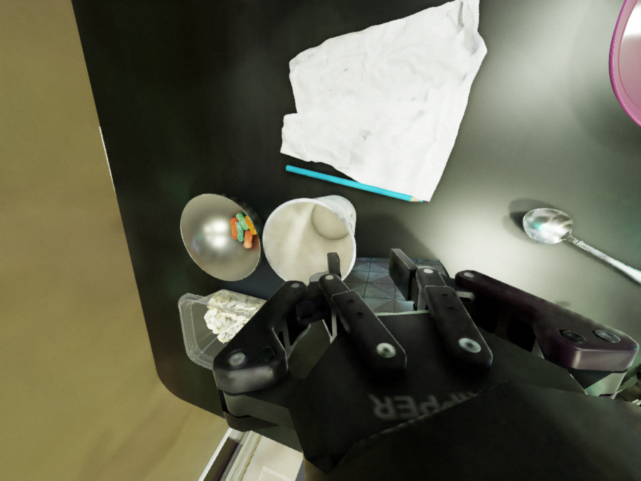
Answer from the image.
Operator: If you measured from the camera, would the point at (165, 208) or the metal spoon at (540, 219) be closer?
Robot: the metal spoon at (540, 219)
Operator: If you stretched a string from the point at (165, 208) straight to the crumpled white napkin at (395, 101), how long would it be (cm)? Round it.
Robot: about 39 cm
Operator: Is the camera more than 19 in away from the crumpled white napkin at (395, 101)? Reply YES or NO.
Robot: NO
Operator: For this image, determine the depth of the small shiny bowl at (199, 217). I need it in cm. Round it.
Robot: about 33 cm
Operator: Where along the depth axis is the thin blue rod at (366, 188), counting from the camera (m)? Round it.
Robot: about 0.27 m
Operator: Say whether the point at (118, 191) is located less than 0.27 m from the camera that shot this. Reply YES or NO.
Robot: NO
